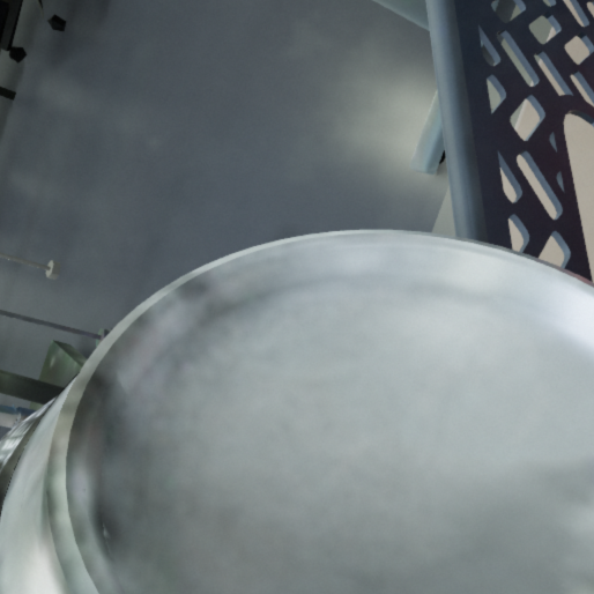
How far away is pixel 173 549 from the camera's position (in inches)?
2.36

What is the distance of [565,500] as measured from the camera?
0.07 m

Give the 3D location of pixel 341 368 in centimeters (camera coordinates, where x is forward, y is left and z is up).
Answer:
(7.3, -0.3, -0.5)

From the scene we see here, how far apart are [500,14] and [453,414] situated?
1.82 m

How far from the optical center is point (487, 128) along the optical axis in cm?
22.0

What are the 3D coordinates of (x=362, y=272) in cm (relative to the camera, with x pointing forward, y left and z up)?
(7.7, -0.5, 0.2)

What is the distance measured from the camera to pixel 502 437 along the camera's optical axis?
0.07 metres

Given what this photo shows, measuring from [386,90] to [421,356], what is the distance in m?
1.99

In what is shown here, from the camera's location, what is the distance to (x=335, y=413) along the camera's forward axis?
0.233 feet

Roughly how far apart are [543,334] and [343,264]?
0.01 m

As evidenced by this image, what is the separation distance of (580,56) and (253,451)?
1.120 ft

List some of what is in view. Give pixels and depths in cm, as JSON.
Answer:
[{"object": "can", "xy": [520, 521], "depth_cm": 6.5}]

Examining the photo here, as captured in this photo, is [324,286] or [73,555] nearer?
[73,555]

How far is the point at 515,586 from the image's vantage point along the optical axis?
0.06 metres

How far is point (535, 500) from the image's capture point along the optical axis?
66 millimetres

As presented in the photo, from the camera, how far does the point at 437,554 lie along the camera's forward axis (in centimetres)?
6.3
